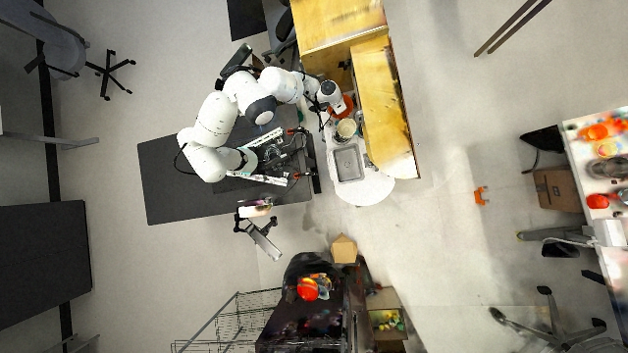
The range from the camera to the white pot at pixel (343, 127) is 1.20 m.
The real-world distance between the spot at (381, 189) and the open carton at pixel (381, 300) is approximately 1.04 m.
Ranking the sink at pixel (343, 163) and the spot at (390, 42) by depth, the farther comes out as the sink at pixel (343, 163).
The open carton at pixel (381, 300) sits 1.53 m from the camera.
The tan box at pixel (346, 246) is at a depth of 1.59 m.
